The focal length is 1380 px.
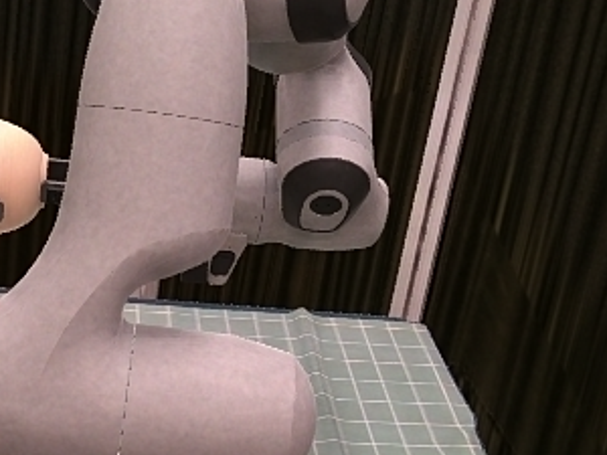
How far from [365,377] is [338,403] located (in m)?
0.082

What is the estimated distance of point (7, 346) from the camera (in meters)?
0.880

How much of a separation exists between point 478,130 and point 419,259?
8.53 inches

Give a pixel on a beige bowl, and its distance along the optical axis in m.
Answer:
[3, 176], 1.338 m

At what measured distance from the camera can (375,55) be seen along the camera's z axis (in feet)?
6.517

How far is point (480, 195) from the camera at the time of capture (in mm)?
1933

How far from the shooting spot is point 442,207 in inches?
76.27

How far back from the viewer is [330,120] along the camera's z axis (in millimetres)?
1341

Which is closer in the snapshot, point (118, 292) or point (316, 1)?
point (118, 292)

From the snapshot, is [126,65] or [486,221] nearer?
[126,65]

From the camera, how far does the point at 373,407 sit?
65.72 inches

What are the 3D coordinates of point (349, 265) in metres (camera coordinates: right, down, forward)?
(0.069, 0.058, 2.098)

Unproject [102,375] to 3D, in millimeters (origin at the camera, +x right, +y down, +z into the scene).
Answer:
(-127, 93, 881)

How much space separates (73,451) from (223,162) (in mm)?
207

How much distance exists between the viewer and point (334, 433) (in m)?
1.597

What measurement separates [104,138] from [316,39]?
7.24 inches

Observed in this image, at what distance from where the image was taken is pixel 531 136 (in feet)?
6.204
